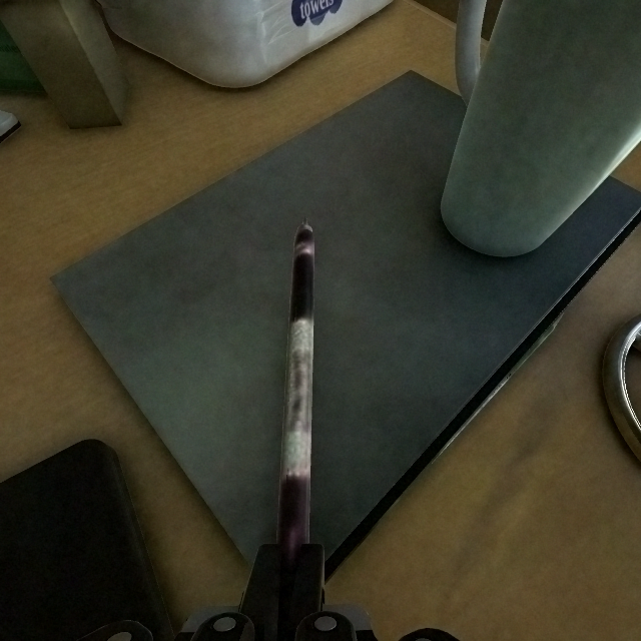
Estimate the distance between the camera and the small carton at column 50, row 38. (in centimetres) Approx. 26.7 cm
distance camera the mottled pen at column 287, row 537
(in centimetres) Approx. 11.5 cm
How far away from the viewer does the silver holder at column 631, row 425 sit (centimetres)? Approx. 19.6 cm
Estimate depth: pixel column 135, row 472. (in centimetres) Approx. 19.3 cm
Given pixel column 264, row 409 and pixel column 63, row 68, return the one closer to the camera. Pixel column 264, row 409
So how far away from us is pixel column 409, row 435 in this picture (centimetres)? Approx. 18.2 cm
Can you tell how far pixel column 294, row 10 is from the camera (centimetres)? Approx. 33.7 cm
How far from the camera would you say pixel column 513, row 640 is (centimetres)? Approx. 16.1 cm
